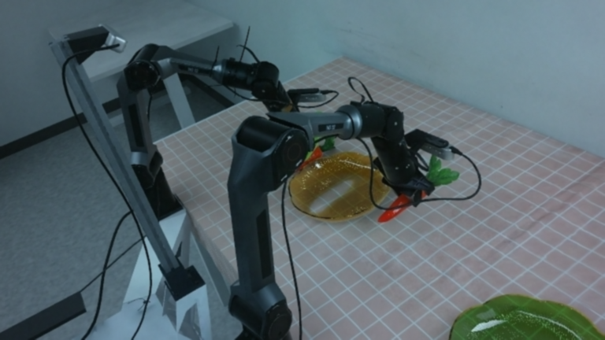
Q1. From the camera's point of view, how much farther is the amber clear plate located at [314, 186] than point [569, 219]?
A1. 9.8 inches.

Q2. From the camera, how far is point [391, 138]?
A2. 34.5 inches.

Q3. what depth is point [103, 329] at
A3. 45.3 inches.

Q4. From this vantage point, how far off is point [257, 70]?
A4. 42.6 inches.

